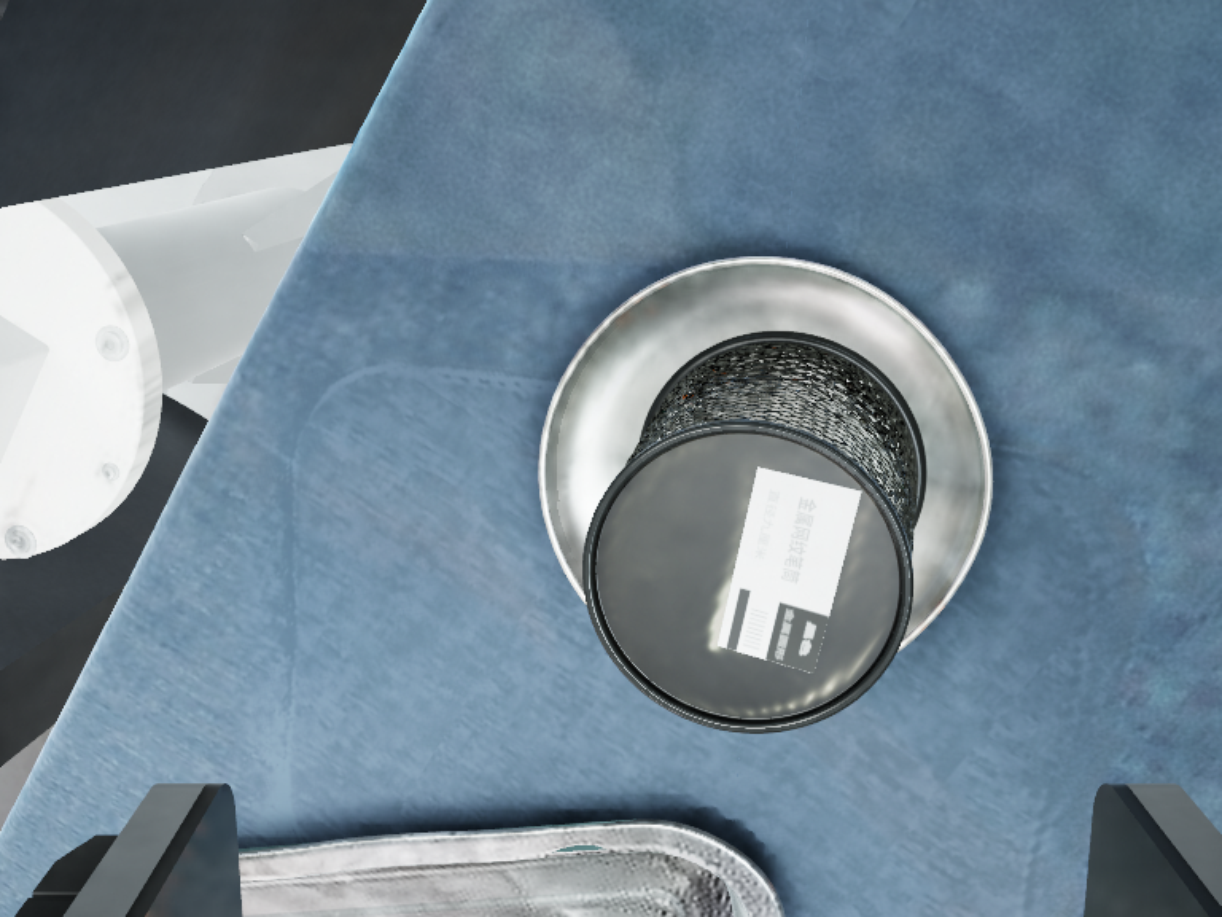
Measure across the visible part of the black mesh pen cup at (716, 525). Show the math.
Physical size ~ 7.8 cm
Edges: (593, 511), (913, 549)
Size in pixels = sqrt((913 - 593)**2 + (549 - 511)**2) = 322 px
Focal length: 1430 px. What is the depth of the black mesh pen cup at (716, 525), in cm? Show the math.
Depth = focal length * physical size / size in pixels = 1430 * 7.8 / 322 = 34.6 cm
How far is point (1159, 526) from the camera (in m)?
0.428
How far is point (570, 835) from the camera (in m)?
0.478
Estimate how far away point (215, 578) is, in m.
0.499
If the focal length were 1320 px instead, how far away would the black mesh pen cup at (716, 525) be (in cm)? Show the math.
Depth = focal length * physical size / size in pixels = 1320 * 7.8 / 322 = 32.0 cm
